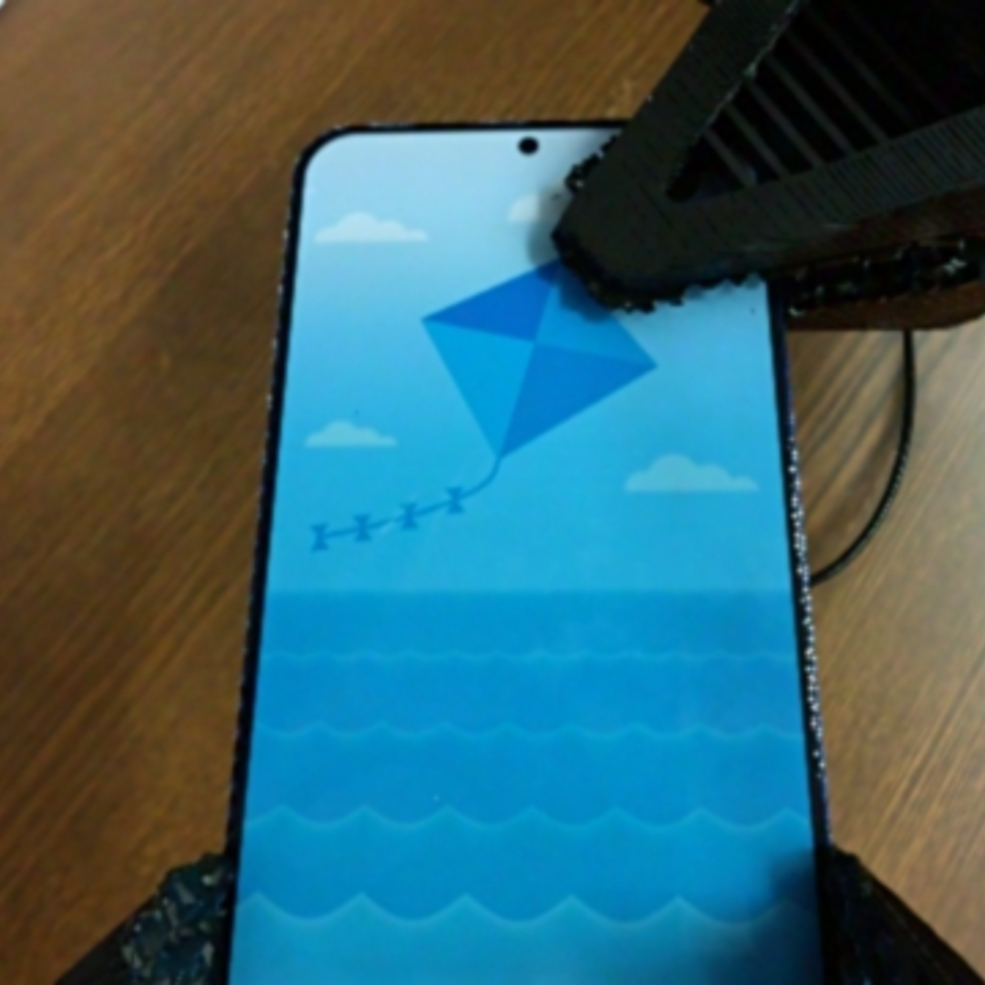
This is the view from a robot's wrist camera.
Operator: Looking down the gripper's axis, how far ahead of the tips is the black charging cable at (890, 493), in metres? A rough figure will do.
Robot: 0.17m
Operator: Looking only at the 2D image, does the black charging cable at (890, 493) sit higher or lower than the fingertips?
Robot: Higher
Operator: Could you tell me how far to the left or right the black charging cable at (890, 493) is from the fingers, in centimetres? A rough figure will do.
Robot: Right: 13cm
